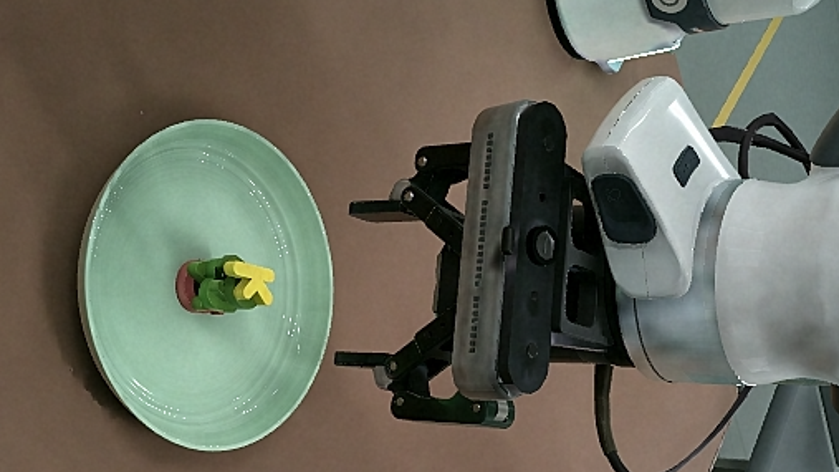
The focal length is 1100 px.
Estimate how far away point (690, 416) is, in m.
1.380
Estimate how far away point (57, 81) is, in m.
0.596
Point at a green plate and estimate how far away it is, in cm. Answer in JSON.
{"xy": [164, 350], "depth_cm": 65.5}
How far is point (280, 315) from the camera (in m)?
0.739
